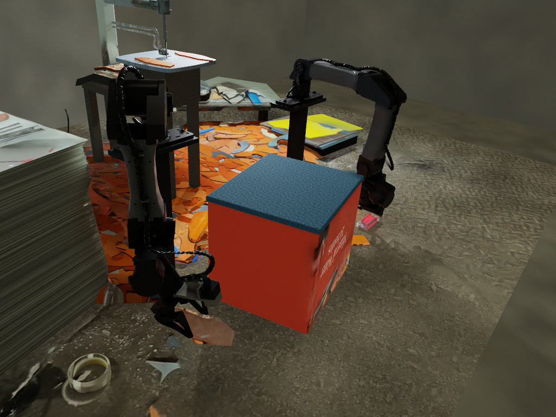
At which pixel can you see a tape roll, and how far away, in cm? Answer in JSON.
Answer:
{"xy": [101, 380], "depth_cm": 96.1}

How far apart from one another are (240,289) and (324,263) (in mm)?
237

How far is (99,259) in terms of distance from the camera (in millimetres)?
1163

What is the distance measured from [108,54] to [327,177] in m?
0.937

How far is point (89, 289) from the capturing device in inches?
45.78

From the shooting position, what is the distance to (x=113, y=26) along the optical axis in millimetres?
1559

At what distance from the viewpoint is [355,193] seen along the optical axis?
1.224m

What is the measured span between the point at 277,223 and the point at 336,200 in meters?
0.175

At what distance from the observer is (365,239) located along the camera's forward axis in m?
1.566

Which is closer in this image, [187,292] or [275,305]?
[187,292]

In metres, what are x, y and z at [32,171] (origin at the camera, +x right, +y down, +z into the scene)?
(-0.501, -0.075, 0.917)

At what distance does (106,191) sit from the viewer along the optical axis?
1596 millimetres

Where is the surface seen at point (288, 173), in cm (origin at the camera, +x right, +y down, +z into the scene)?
(2.8, -9.7, 124.2)

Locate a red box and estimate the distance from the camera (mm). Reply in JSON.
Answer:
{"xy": [267, 241], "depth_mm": 1072}

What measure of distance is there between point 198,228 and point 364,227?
59.0 cm

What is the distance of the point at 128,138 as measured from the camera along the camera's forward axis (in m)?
0.709

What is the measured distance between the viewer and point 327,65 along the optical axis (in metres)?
1.405

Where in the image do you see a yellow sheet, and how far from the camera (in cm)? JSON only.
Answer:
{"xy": [326, 121], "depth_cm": 245.5}

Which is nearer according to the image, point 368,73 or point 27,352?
point 27,352

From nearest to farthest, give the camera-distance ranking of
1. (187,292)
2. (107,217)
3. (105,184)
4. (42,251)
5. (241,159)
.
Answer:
1. (187,292)
2. (42,251)
3. (107,217)
4. (105,184)
5. (241,159)
